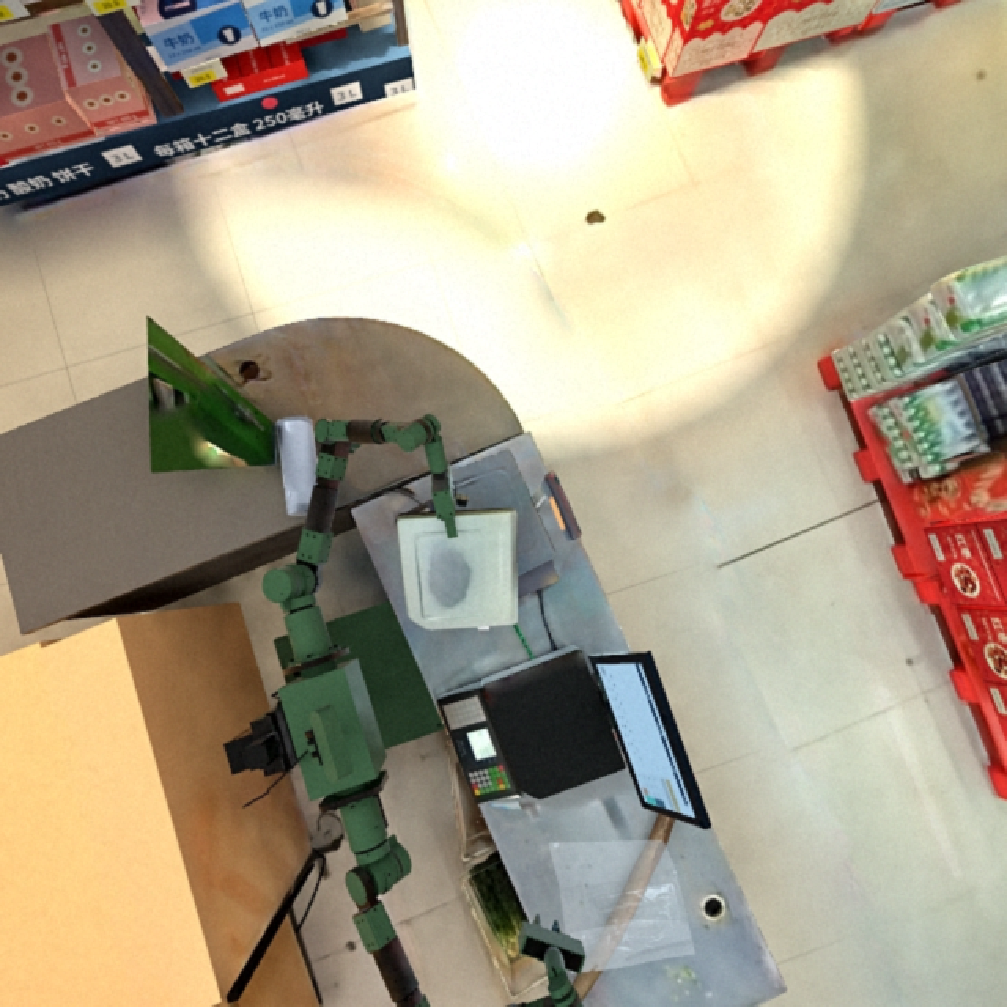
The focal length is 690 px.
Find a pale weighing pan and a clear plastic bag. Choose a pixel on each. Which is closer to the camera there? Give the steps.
Pale weighing pan: at (460, 565), depth ≈ 174.7 cm
Clear plastic bag: at (606, 900), depth ≈ 194.5 cm
Compare the depths: 174.7 < 194.5
Closer to the camera: pale weighing pan
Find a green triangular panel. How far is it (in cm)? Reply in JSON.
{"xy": [203, 436], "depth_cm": 195.7}
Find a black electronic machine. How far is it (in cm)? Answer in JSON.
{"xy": [534, 724], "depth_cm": 190.9}
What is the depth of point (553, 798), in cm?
201.7
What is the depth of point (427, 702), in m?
2.55
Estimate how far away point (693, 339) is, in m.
3.00
